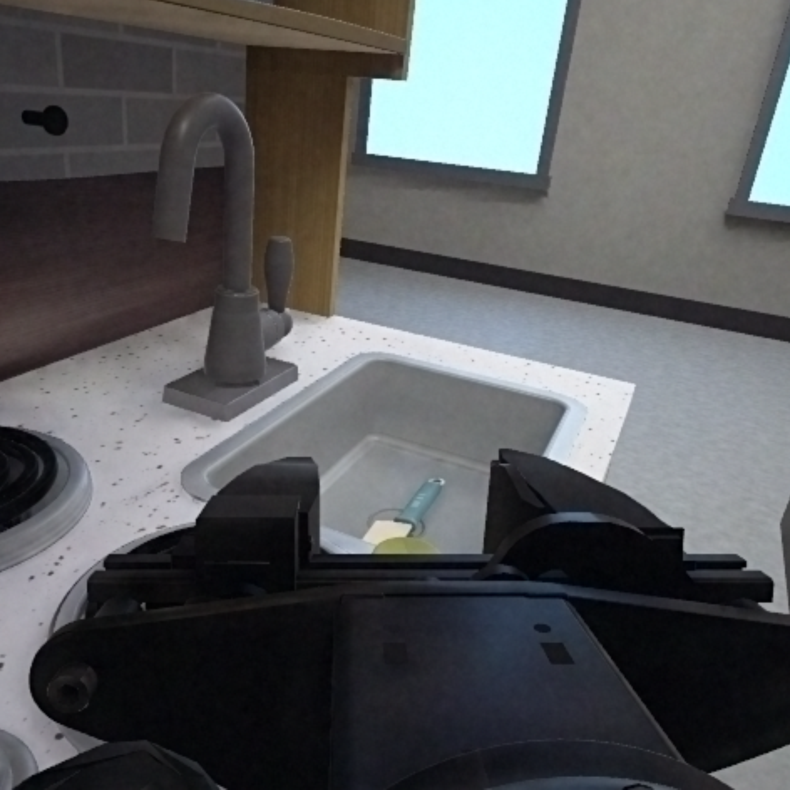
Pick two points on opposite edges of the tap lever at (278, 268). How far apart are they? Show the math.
Real size ≈ 5.6 cm
Endpoints: (278, 236), (278, 312)
Size in the image = 312 − 236 = 76 px
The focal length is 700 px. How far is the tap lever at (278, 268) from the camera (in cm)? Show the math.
Distance from the camera = focal length × real size ÷ size in the image = 700 × 5.6 ÷ 76 = 51.6 cm
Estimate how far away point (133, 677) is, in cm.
8.4
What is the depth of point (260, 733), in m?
0.085
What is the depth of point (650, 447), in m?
1.857
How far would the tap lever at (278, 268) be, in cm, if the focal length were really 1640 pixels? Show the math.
Distance from the camera = focal length × real size ÷ size in the image = 1640 × 5.6 ÷ 76 = 120.8 cm
